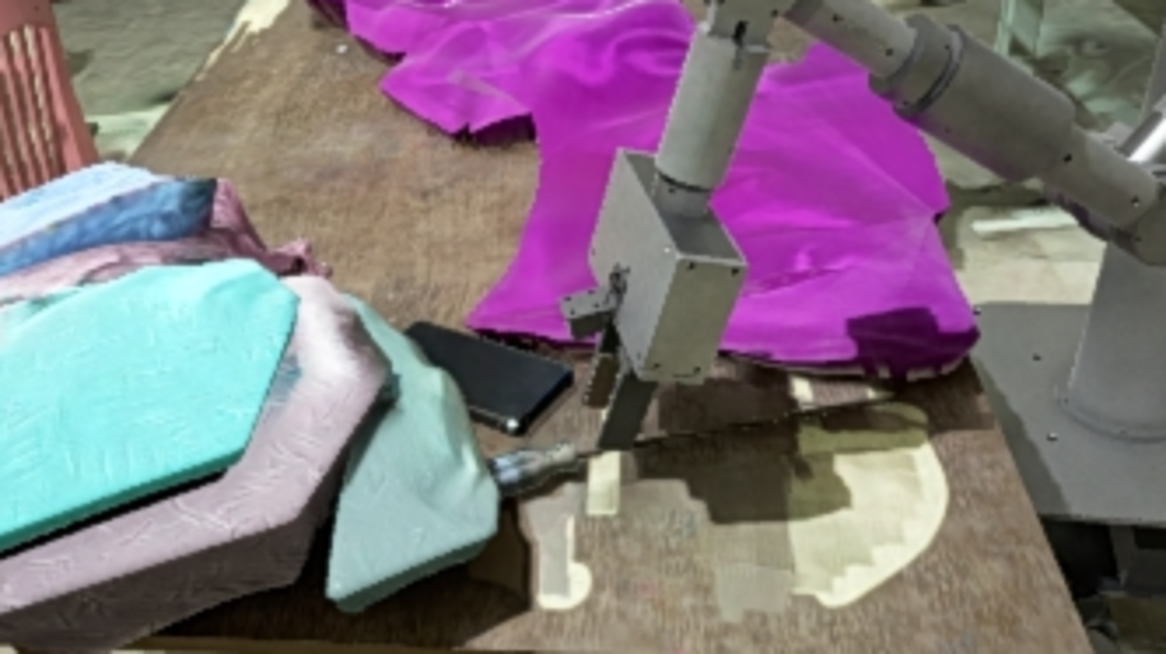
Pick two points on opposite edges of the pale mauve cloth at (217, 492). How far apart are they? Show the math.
Actual size ≈ 27.7 cm
Edges: (37, 650), (381, 349)
Size in pixels = √((381 − 37)² + (650 − 349)²) = 457 px
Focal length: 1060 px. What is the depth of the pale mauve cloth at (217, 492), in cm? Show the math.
Distance from the camera = focal length × actual size / size in pixels = 1060 × 27.7 / 457 = 64.2 cm
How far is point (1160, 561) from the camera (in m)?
1.381
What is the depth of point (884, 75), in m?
0.634
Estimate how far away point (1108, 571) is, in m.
1.450
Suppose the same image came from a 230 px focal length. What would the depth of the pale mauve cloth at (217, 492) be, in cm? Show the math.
Distance from the camera = focal length × actual size / size in pixels = 230 × 27.7 / 457 = 13.9 cm
